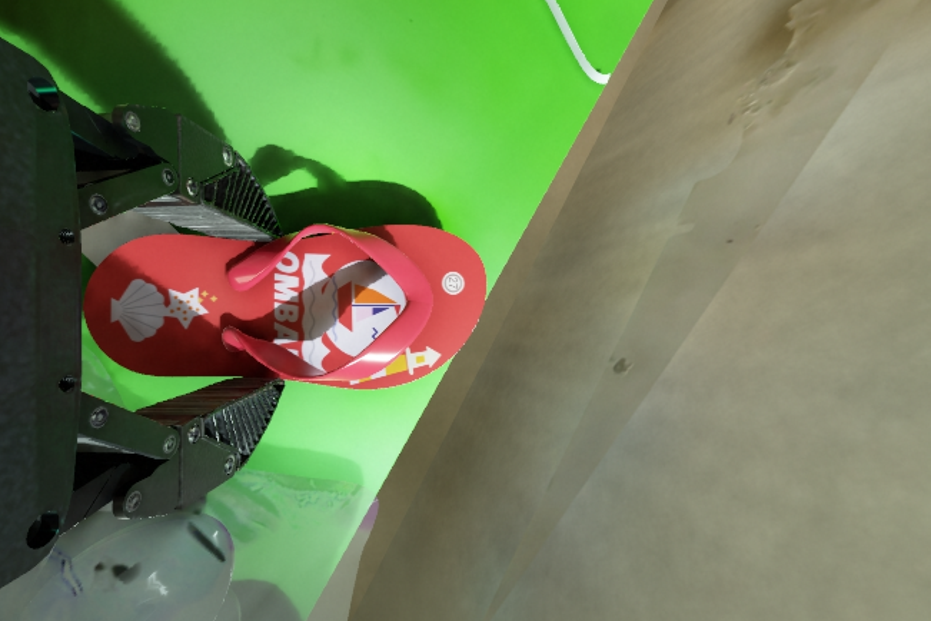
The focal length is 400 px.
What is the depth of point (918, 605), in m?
0.300
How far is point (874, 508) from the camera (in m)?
0.345
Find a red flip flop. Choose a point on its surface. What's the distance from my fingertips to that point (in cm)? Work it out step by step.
Where the fingertips would meet: at (261, 308), depth ≈ 19.1 cm
Red flip flop: at (343, 286), depth ≈ 18.7 cm
Ahead = object depth - fingertip depth = 18.7 - 19.1 = -0.4 cm
Right of the fingertips ≈ 4.0 cm
Down from the fingertips ≈ -1.0 cm
Total distance = √(ahead² + right² + down²) = √((-0.4)² + 4.0² + (-1.0)²) = 4.1 cm
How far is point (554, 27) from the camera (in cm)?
25.4
